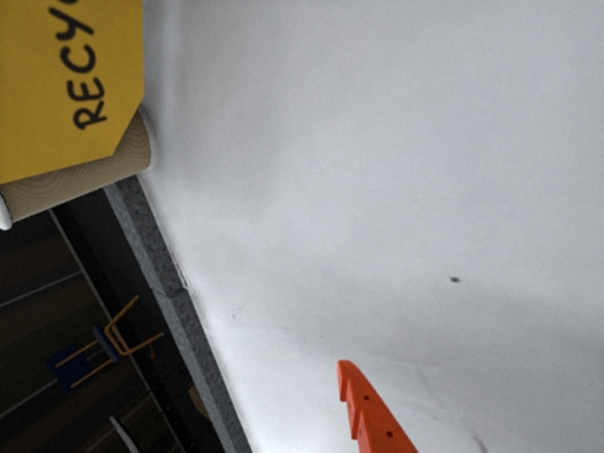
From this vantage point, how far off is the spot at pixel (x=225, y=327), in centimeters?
Approximately 23.6 centimeters.
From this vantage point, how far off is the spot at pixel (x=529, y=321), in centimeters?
Approximately 9.2 centimeters.
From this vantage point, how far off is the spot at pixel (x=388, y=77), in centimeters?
Approximately 8.8 centimeters.
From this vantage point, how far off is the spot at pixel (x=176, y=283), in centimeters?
Approximately 24.7 centimeters.
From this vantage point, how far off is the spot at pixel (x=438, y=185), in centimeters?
Approximately 9.2 centimeters.
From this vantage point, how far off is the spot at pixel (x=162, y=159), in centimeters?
Approximately 18.8 centimeters.
